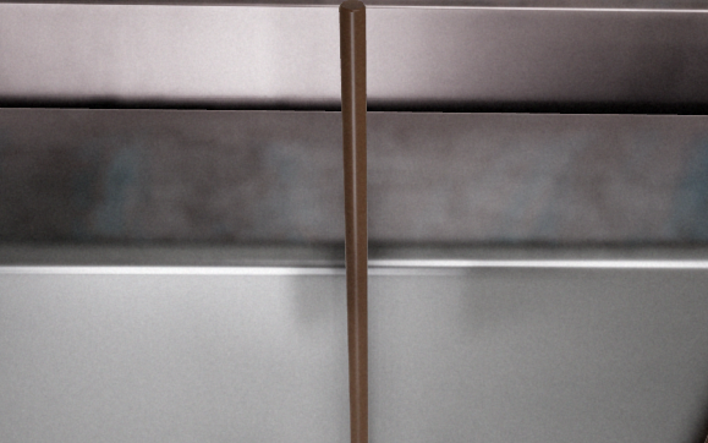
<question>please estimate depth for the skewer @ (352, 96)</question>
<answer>3.9 inches.</answer>
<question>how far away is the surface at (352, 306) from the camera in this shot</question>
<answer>4.7 inches.</answer>
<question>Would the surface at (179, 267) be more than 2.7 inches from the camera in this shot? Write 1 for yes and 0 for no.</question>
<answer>1</answer>
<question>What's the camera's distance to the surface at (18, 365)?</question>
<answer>5.3 inches.</answer>
